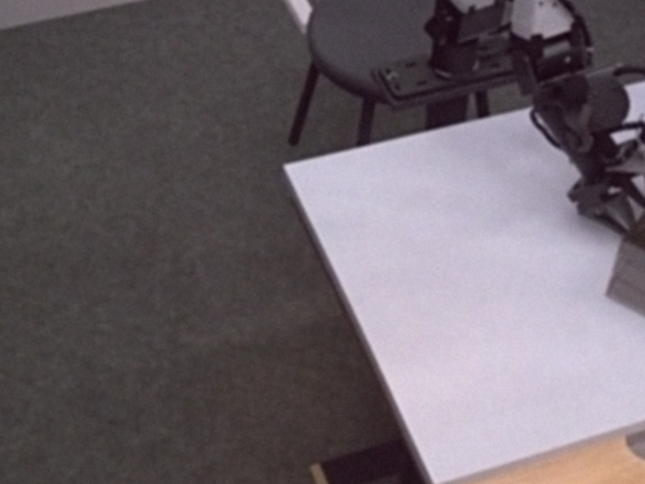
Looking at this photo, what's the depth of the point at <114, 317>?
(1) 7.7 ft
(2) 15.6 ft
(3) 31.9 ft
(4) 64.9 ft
1
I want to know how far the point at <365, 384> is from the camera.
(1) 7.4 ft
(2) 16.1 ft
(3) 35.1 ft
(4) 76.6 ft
1
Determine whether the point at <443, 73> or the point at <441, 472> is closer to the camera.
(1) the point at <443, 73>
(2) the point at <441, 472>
2
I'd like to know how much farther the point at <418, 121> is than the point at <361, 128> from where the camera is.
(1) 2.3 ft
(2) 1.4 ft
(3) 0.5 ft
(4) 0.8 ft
2
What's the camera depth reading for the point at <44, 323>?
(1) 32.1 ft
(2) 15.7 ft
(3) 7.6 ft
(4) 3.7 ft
3
